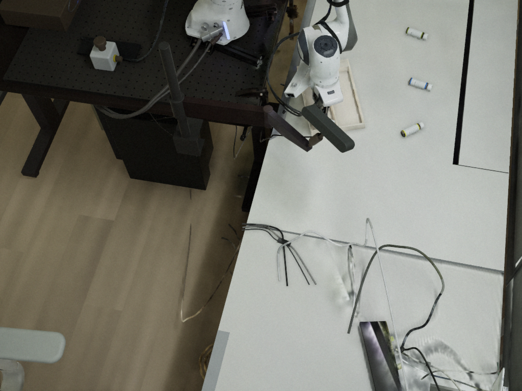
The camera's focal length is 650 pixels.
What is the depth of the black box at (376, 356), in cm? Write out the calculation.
Physical size ≈ 7.5 cm
Edge pixels: (367, 359), (393, 353)
Apparent size = √((393 - 367)² + (359 - 353)²) = 27 px
Depth = focal length · physical size / apparent size = 650 · 7.5 / 27 = 180.6 cm
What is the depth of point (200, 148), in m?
2.185
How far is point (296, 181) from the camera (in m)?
2.082
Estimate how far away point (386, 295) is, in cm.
187.9
